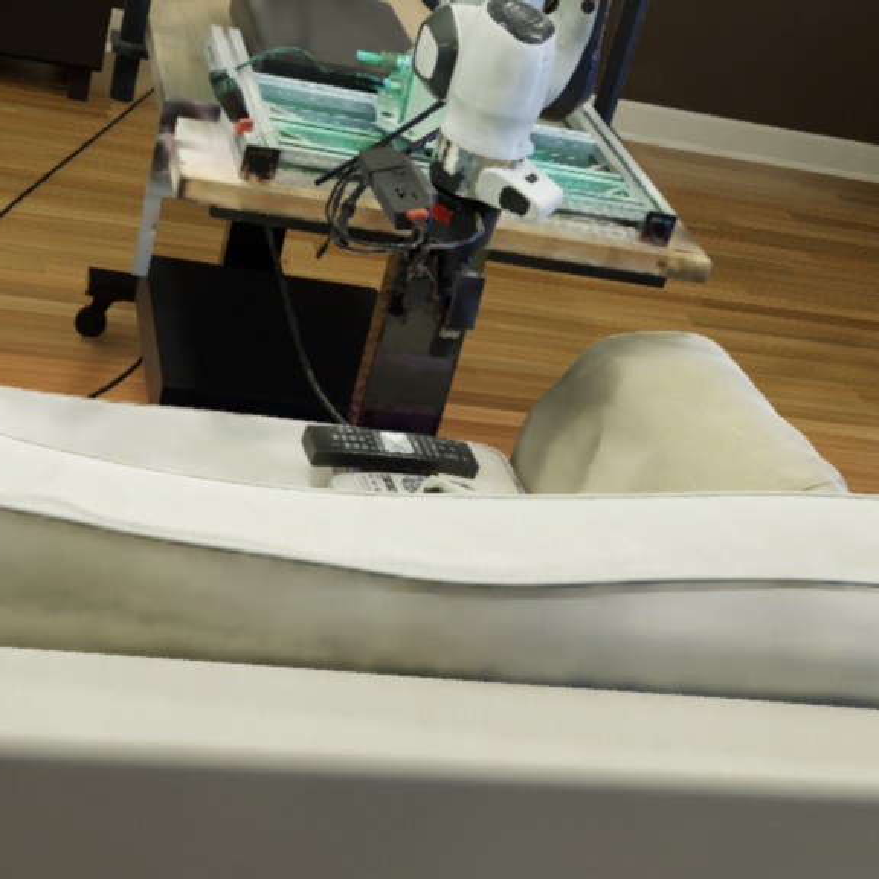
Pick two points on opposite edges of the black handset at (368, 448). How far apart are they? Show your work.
True span ≈ 19.1 cm
Edge pixels: (302, 444), (474, 457)
Span in the image = √((474 − 302)² + (457 − 444)²) = 172 px
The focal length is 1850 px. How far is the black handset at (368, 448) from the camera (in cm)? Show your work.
Distance = focal length × true span ÷ span in the image = 1850 × 19.1 ÷ 172 = 205.4 cm
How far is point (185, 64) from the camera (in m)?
2.277
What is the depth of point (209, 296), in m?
2.962
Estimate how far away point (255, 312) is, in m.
2.956
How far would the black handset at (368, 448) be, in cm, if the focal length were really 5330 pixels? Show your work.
Distance = focal length × true span ÷ span in the image = 5330 × 19.1 ÷ 172 = 591.9 cm
